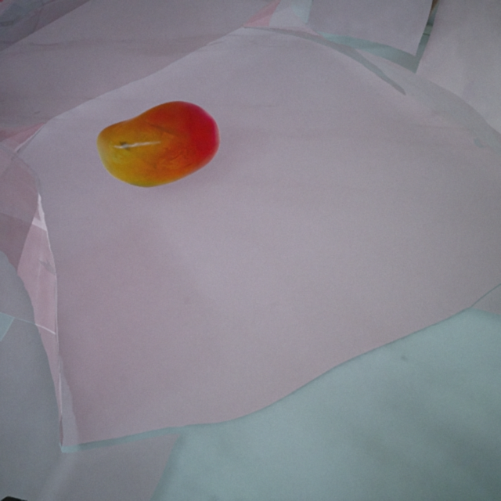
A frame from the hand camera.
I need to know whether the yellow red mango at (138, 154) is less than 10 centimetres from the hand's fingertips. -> No
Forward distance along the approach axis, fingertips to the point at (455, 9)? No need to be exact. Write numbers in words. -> Twenty centimetres
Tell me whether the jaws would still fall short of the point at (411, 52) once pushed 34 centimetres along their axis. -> No
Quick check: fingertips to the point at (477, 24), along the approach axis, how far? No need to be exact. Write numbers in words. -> Eighteen centimetres
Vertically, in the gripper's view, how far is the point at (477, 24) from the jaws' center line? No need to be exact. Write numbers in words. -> Eight centimetres up
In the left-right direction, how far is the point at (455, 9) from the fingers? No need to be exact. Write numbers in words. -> Eight centimetres right
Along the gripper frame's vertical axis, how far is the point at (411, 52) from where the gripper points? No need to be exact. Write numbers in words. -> Seven centimetres up
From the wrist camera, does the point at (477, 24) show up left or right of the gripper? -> Right
